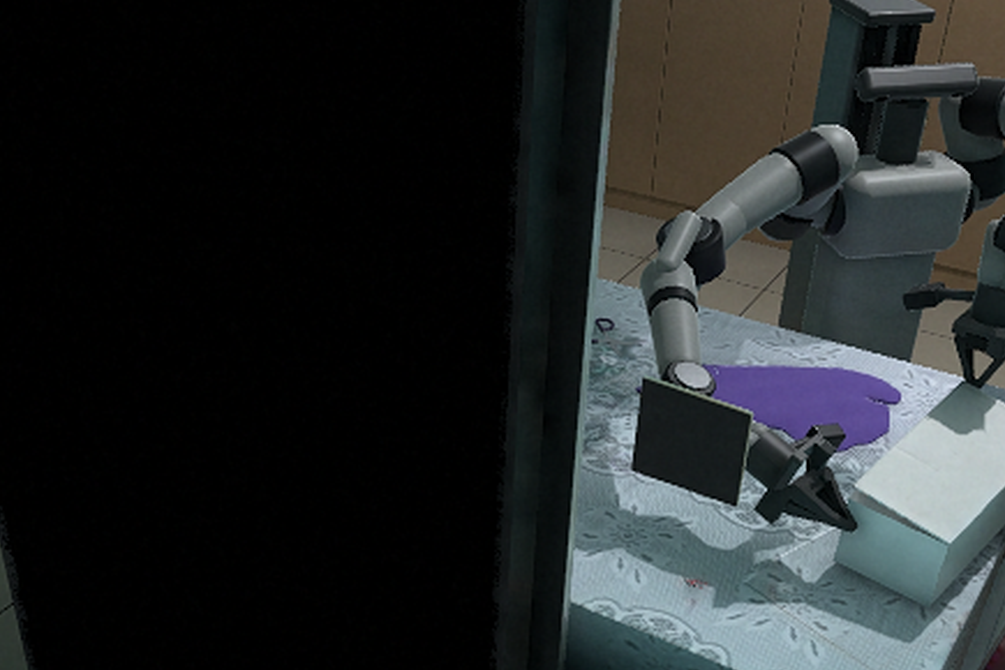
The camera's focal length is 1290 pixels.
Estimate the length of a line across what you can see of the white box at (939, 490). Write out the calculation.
Real size ≈ 16.7 cm
Edge pixels: (891, 446), (991, 538)
Size in pixels = √((991 − 891)² + (538 − 446)²) = 136 px
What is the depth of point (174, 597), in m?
1.78
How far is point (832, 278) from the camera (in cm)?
199.4
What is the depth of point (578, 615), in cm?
148.2
